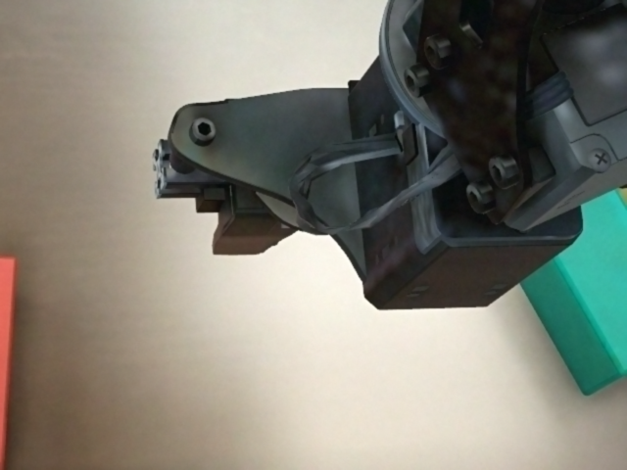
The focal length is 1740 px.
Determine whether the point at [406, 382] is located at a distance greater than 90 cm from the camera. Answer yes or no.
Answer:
no
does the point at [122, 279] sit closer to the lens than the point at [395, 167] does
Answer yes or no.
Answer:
no
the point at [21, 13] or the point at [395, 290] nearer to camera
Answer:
The nearer one is the point at [395, 290].
